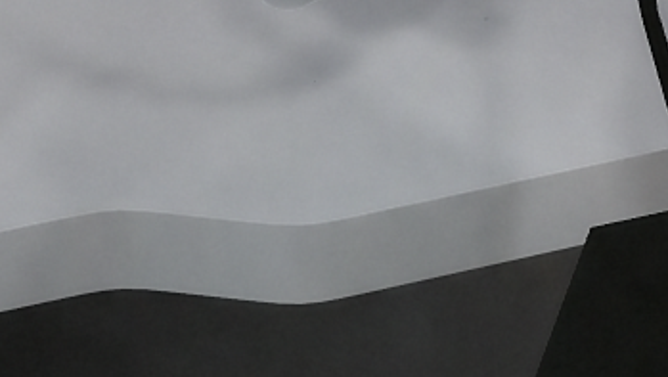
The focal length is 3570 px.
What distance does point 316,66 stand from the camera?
37.12 inches

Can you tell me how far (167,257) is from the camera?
896mm

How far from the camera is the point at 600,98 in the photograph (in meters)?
0.929

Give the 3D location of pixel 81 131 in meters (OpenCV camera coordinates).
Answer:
(-0.065, -0.015, 0.918)

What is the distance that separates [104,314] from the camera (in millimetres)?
1658

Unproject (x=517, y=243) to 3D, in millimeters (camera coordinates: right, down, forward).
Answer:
(47, 14, 909)

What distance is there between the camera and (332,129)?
0.918 m

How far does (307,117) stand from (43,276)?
8.2cm

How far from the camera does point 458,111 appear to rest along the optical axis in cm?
92.4

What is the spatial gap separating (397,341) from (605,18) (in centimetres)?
77.6

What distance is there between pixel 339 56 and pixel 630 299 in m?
0.170

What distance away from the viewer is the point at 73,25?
0.960 m

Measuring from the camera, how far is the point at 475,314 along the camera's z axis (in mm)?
1734

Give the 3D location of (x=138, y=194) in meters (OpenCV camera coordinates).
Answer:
(-0.049, 0.001, 0.894)

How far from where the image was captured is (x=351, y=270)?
89.5 centimetres
